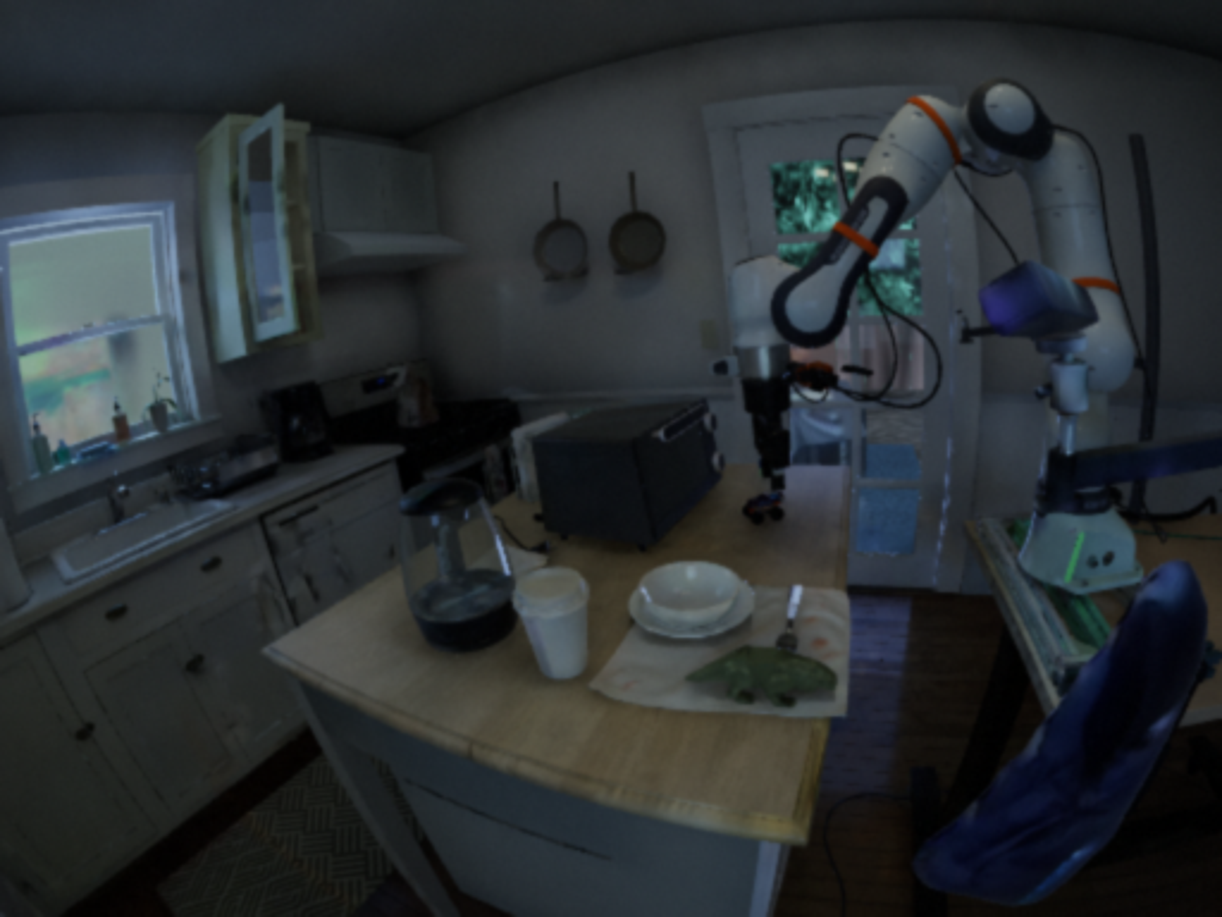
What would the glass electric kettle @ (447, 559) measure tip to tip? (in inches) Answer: 8.8 inches.
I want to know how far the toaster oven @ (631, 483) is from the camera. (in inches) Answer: 34.9 inches.
